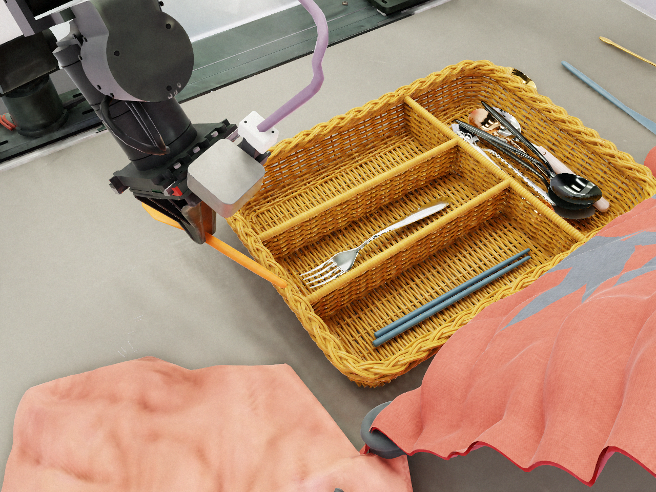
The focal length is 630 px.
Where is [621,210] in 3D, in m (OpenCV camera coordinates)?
(0.321, -0.039, 0.687)

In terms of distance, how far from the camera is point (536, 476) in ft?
1.719

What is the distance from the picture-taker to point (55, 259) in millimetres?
685

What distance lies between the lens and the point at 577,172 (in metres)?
0.724

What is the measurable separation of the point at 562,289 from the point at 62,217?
0.550 meters

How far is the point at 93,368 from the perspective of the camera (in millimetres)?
600

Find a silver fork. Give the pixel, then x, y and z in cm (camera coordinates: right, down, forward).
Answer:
(343, 260), at (1.6, 1.5, 65.9)

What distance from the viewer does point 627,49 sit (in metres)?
0.894

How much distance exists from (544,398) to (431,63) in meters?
0.656

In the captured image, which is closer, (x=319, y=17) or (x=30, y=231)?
(x=319, y=17)

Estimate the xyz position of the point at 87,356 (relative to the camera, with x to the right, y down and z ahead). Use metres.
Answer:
(-0.232, 0.107, 0.609)

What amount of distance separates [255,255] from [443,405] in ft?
0.818

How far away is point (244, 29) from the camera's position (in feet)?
3.100

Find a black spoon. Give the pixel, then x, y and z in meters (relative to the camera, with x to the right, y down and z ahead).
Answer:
[565,188], at (0.262, -0.063, 0.696)

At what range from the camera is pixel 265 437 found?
51.6 centimetres

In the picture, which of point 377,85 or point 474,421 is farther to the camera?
point 377,85

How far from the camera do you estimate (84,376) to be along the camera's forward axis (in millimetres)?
576

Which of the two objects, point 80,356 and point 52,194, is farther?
point 52,194

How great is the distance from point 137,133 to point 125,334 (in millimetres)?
235
